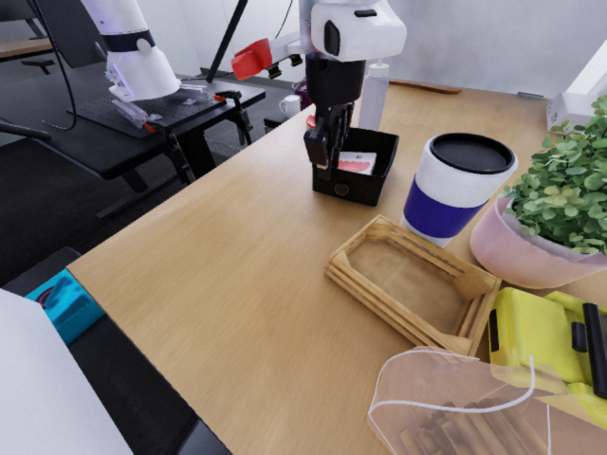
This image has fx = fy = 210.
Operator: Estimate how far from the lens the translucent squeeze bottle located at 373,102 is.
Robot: Measured from the camera, the translucent squeeze bottle located at 373,102 is 459 mm away.
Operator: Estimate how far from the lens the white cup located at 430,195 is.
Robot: Measured from the camera, the white cup located at 430,195 is 248 mm away.
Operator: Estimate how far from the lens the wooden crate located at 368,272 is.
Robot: Measured from the camera, the wooden crate located at 368,272 is 313 mm away.
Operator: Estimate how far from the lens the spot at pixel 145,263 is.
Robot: Measured from the camera, the spot at pixel 145,263 is 346 mm away.
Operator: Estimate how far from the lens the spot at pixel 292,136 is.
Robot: Measured from the camera, the spot at pixel 292,136 is 603 mm away.
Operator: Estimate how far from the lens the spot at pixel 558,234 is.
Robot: Measured from the camera, the spot at pixel 558,234 is 237 mm away.
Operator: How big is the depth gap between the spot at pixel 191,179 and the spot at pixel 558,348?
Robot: With the spot at pixel 558,348 set to zero depth, the spot at pixel 191,179 sits at 1486 mm.
